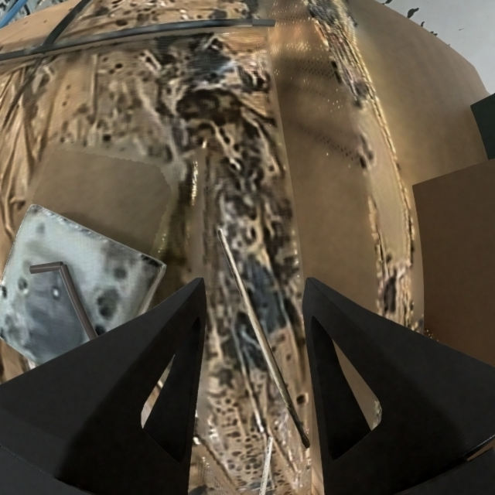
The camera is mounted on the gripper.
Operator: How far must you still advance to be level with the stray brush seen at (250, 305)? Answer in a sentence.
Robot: Along where the gripper points, the separation between its tips and the stray brush seen at (250, 305) is 3.6 centimetres.
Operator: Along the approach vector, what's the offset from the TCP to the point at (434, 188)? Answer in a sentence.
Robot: The approach-axis offset between the TCP and the point at (434, 188) is 1.3 centimetres.
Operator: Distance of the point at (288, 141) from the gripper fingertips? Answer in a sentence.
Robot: The straight-line distance between the gripper tips and the point at (288, 141) is 10.9 centimetres.
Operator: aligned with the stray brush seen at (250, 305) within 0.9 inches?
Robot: No
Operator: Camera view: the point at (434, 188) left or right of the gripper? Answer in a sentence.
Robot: The lateral correction needed for the point at (434, 188) is to the right.
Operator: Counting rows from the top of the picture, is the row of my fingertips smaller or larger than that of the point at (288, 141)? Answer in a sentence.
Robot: The row number is larger for the fingertips.
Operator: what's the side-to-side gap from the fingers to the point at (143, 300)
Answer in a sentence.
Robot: The sideways correction needed to align the end effector with the point at (143, 300) is 5.2 centimetres to the left.
